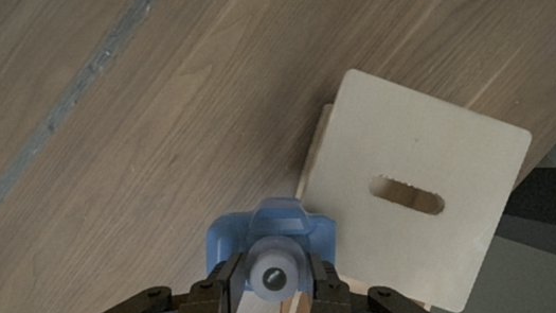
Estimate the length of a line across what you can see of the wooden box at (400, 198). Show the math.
True size ≈ 14.8 cm
Edges: (370, 284), (436, 97)
Apparent size = √((436 - 370)² + (284 - 97)²) = 198 px
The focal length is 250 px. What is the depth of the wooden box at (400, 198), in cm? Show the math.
Depth = focal length × true size / apparent size = 250 × 14.8 / 198 = 18.7 cm
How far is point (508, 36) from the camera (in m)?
0.293
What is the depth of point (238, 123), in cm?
29.8
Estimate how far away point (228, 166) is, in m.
0.301
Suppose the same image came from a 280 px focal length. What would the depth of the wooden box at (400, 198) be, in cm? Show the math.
Depth = focal length × true size / apparent size = 280 × 14.8 / 198 = 20.9 cm
